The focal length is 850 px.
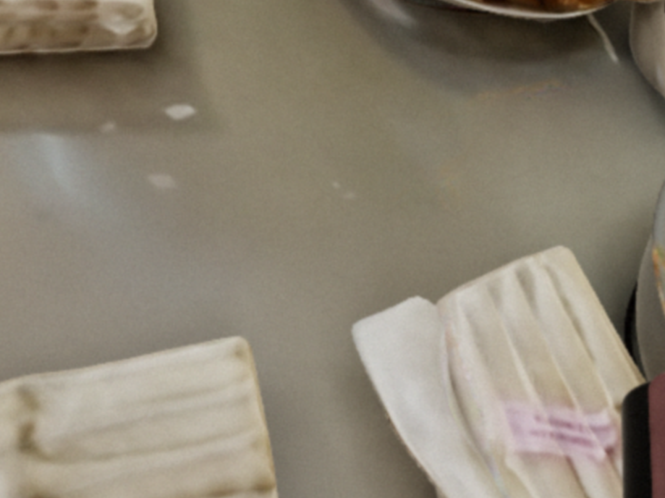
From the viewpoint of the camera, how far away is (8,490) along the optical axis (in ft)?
0.900

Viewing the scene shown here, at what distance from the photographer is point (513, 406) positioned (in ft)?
1.016

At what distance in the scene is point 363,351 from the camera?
0.329m

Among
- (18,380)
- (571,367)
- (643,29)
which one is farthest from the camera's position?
(643,29)

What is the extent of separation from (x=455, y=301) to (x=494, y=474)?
0.229 ft

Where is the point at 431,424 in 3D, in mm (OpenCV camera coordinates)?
(36, 65, 310)

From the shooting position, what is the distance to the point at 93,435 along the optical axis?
0.944 ft

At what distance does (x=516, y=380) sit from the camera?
1.036ft

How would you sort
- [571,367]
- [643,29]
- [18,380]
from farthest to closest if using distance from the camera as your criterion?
[643,29] > [571,367] > [18,380]

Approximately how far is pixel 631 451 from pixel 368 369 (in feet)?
0.698

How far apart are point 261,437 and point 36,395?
7.5cm

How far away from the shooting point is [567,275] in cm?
34.6

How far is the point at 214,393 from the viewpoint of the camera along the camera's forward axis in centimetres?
30.3

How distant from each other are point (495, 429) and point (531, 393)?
0.074ft

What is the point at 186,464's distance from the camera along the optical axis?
0.951 feet

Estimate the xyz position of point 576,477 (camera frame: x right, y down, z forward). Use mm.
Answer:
(88, 83, 301)

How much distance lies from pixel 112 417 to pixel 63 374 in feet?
0.073

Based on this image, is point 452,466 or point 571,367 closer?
point 452,466

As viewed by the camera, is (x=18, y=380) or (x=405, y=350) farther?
(x=405, y=350)

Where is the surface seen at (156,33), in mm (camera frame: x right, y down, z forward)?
(-86, -106, 424)

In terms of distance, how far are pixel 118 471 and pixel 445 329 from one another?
0.129 metres

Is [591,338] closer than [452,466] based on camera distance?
No

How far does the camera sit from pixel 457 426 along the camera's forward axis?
31.0cm
